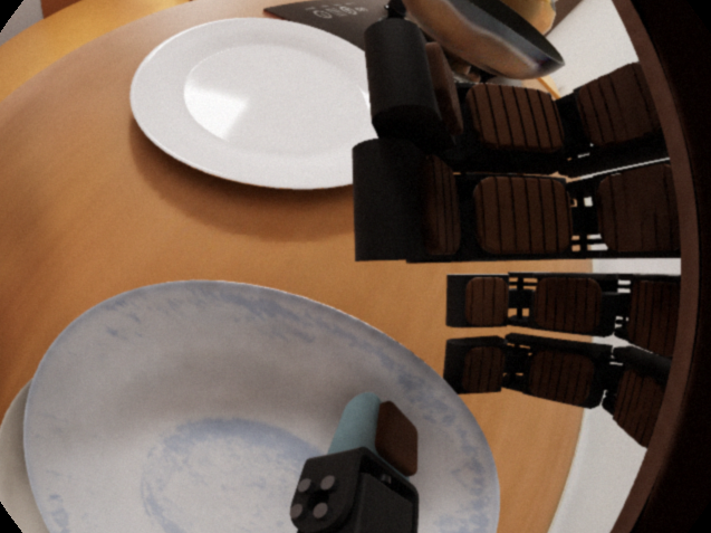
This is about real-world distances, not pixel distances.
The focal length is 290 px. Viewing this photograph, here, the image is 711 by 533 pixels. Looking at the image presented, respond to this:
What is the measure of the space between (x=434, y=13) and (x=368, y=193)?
0.353m

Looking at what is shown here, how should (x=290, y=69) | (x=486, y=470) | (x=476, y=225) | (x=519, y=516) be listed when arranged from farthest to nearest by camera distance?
(x=290, y=69) > (x=519, y=516) > (x=486, y=470) > (x=476, y=225)

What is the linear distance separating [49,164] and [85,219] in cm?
7.1

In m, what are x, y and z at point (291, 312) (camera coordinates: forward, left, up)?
(0.089, 0.020, -0.014)

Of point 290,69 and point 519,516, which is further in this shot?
point 290,69

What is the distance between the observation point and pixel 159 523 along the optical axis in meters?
0.077

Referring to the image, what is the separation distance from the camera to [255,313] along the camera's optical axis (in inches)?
3.54

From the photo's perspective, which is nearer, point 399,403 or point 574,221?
point 574,221

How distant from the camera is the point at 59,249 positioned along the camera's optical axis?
0.112 meters

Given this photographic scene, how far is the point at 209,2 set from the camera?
25.2 centimetres

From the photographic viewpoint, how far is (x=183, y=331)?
0.090m

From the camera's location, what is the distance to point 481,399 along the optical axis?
19.0 cm

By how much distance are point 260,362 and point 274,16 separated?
40.8 cm

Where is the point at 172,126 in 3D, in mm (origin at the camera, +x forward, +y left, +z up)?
(155, 123, 94)

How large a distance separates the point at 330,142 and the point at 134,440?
0.231m

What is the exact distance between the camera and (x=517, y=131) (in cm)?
5.6

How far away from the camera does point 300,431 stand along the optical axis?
0.335 ft
